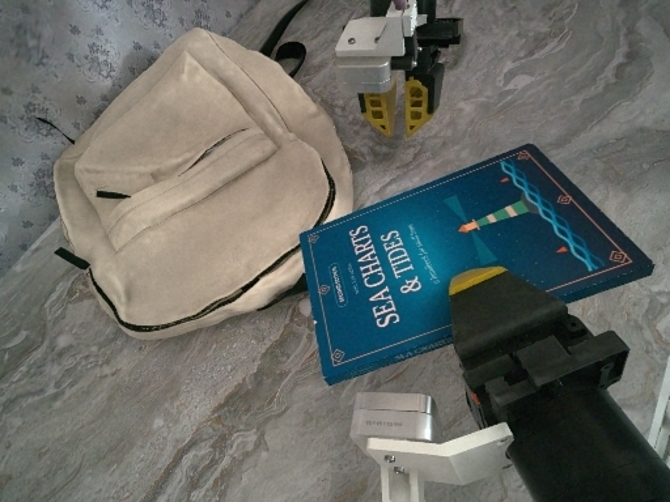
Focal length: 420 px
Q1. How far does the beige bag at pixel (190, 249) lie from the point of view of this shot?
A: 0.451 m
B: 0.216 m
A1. A

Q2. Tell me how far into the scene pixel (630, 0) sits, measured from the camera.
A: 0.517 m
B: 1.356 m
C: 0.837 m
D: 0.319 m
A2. A

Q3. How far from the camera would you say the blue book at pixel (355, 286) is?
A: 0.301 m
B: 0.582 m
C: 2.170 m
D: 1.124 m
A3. A

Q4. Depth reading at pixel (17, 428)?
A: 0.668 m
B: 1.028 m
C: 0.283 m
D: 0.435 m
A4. D

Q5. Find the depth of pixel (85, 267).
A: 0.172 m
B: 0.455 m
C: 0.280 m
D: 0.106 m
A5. B

